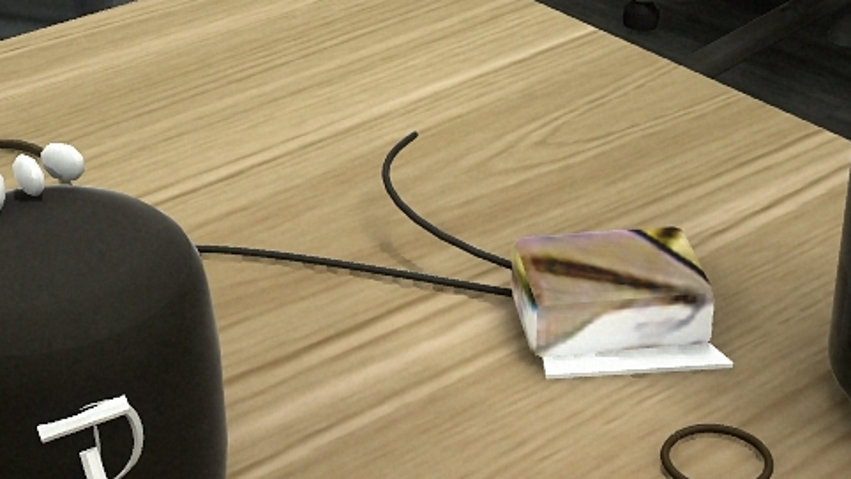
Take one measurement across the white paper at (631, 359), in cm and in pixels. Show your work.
Actual span ≈ 6.0 cm
Edge pixels: (544, 365), (723, 354)
Apparent span = sqrt((723 - 544)^2 + (365 - 354)^2) = 179 px
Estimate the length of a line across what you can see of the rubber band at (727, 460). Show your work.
Actual span ≈ 3.3 cm
Edge pixels: (660, 454), (773, 465)
Apparent span = sqrt((773 - 660)^2 + (465 - 454)^2) = 114 px
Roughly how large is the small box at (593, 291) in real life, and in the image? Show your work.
Actual span ≈ 6.6 cm
Edge pixels: (513, 298), (709, 282)
Apparent span = sqrt((709 - 513)^2 + (298 - 282)^2) = 197 px
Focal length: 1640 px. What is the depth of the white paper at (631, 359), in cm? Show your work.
Depth = focal length * actual span / apparent span = 1640 * 6.0 / 179 = 55.0 cm
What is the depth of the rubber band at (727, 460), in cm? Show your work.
Depth = focal length * actual span / apparent span = 1640 * 3.3 / 114 = 47.5 cm
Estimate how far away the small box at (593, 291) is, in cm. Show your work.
Depth = focal length * actual span / apparent span = 1640 * 6.6 / 197 = 54.9 cm
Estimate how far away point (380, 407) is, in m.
0.532
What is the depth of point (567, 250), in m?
0.563
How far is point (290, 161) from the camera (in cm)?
67.7
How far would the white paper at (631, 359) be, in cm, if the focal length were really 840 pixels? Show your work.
Depth = focal length * actual span / apparent span = 840 * 6.0 / 179 = 28.2 cm
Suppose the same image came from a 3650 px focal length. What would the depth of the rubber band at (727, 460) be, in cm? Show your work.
Depth = focal length * actual span / apparent span = 3650 * 3.3 / 114 = 105.7 cm
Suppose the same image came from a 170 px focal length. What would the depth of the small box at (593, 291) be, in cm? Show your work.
Depth = focal length * actual span / apparent span = 170 * 6.6 / 197 = 5.7 cm
